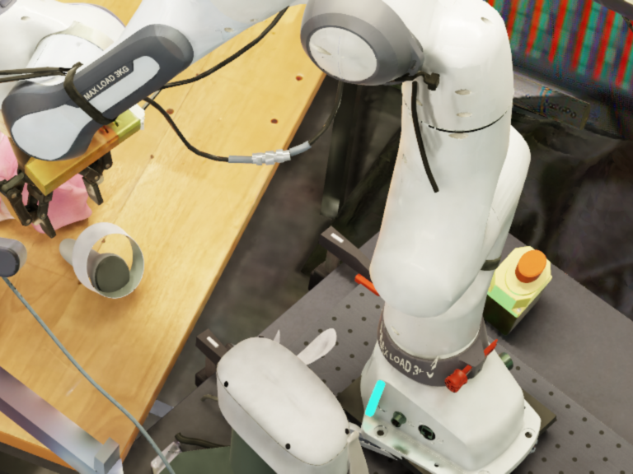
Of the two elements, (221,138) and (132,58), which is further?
(221,138)

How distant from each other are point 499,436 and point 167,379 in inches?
47.30

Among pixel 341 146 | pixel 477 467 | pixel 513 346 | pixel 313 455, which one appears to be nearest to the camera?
pixel 313 455

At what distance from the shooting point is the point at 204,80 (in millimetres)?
3044

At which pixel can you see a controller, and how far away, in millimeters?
(109,283), 2786 millimeters

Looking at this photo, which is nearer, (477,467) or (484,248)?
(484,248)

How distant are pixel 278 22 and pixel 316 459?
76.8 centimetres

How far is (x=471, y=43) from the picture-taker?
89.92 inches

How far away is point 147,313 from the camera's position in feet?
9.252

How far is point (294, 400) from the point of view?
2566 mm

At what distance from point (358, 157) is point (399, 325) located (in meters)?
1.510

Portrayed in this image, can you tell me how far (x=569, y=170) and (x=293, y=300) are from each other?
528mm

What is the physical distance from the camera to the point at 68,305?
2.818 m

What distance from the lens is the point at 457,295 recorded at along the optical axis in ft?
8.072

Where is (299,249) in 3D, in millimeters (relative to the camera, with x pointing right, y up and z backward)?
(-28, -21, -3997)

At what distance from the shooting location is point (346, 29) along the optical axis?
2.219 m

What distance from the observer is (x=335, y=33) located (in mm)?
2226

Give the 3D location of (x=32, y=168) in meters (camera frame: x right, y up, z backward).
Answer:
(-0.307, 0.075, -2.579)
